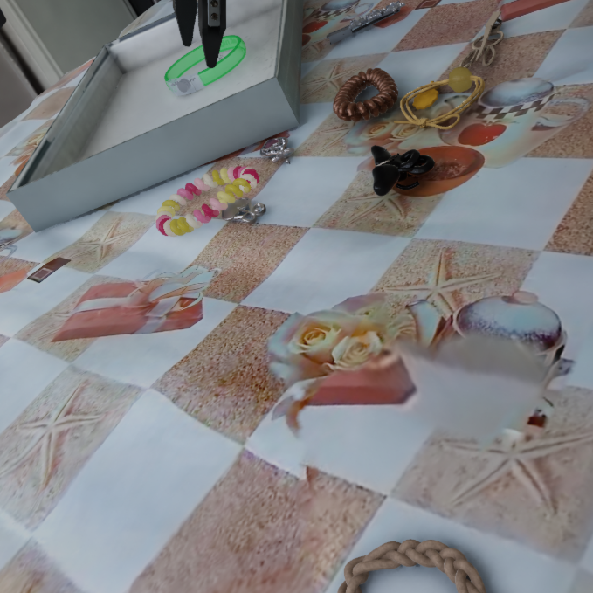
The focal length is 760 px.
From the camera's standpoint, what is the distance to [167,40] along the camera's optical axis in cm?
78.3

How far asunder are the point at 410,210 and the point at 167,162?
21.9 cm

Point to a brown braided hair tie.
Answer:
(345, 592)

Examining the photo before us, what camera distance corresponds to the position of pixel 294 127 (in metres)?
0.53

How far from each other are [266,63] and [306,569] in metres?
0.48

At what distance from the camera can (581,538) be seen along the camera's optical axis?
0.23 m

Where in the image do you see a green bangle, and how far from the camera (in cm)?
[211,74], 65.4 cm

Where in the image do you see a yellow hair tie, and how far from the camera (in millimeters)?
[461, 84], 450 millimeters

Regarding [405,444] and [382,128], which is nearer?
[405,444]

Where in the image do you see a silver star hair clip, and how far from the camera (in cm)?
(391,8), 59.3 cm

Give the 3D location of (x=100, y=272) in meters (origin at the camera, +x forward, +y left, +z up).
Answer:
(0.478, 0.123, 0.015)

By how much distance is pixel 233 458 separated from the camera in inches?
12.05

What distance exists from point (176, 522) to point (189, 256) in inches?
7.70

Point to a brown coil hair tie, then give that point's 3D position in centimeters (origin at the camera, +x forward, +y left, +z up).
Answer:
[354, 111], at (47.9, -3.6, 11.7)

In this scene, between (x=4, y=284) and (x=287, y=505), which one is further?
(x=4, y=284)

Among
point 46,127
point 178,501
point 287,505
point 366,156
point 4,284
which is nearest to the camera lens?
point 287,505

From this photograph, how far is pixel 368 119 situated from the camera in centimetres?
47.3

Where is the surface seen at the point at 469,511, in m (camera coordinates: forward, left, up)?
(0.247, -0.056, -0.070)

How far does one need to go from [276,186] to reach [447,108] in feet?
0.37

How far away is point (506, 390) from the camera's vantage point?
0.28 meters

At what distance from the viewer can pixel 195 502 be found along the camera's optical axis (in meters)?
0.30

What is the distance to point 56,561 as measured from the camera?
30.4cm
